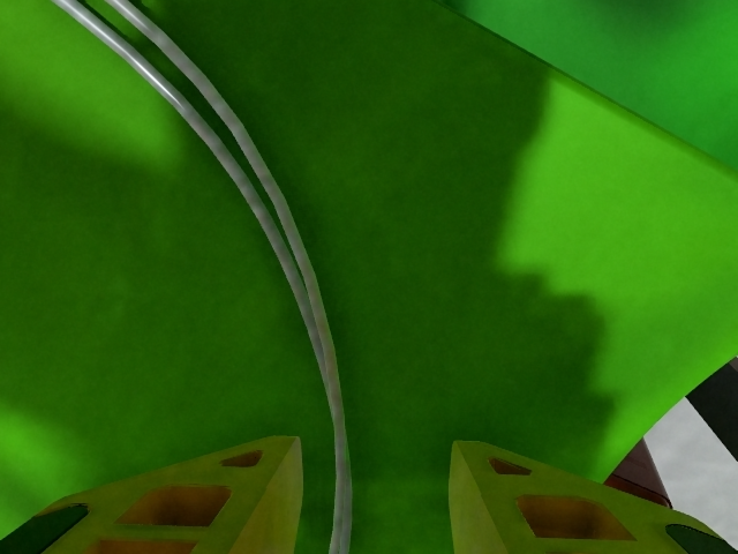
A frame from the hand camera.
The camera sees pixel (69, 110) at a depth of 8.1 cm.
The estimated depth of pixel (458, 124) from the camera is 8.1 cm.
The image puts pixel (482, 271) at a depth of 9.2 cm.
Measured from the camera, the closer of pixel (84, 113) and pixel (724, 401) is pixel (84, 113).
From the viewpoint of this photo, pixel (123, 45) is 7.4 cm away.
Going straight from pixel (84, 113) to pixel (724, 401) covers 45.2 cm.
